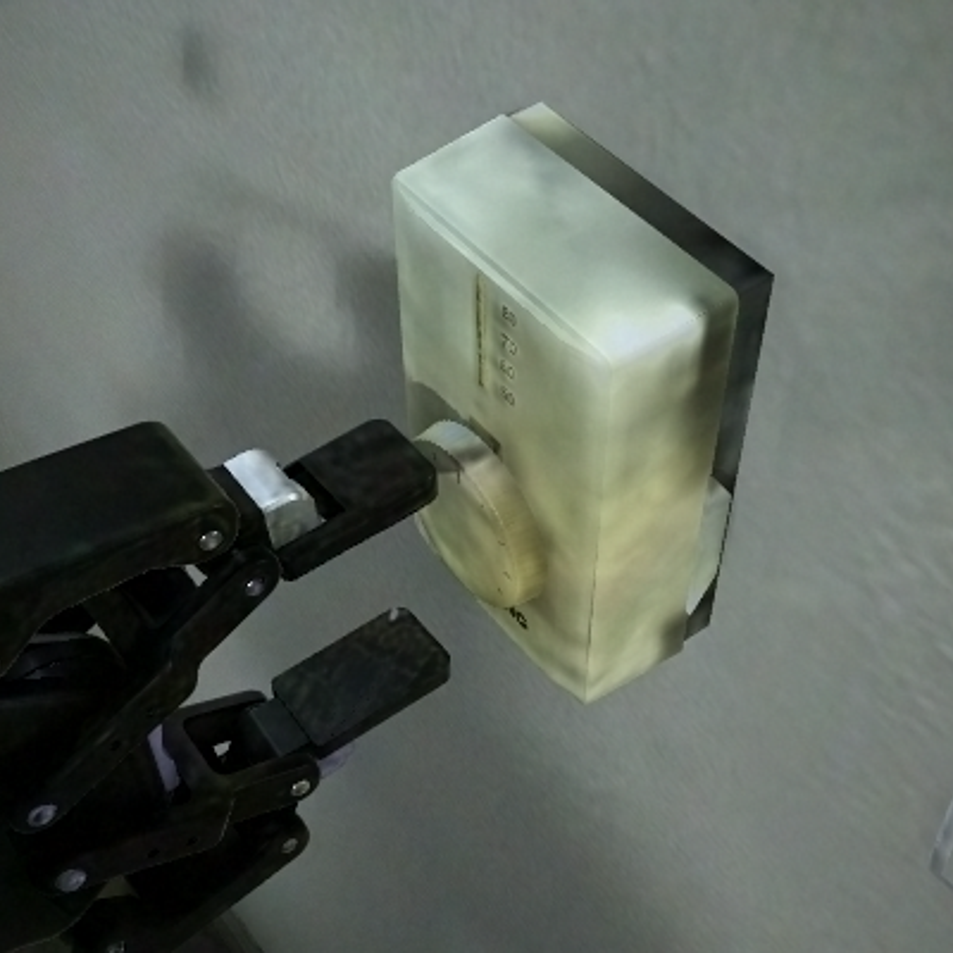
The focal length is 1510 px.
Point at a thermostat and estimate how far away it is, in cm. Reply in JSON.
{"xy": [653, 399], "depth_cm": 27.9}
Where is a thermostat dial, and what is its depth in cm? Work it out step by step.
Position in the image: (482, 494)
Edges: (432, 426), (519, 602)
Size in the image = sqrt((519 - 432)^2 + (602 - 426)^2) = 196 px
Actual size ≈ 4.3 cm
Distance from the camera = focal length * actual size / size in the image = 1510 * 4.3 / 196 = 33.1 cm
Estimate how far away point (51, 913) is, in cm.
30.9
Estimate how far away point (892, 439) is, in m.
0.272
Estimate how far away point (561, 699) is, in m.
0.467
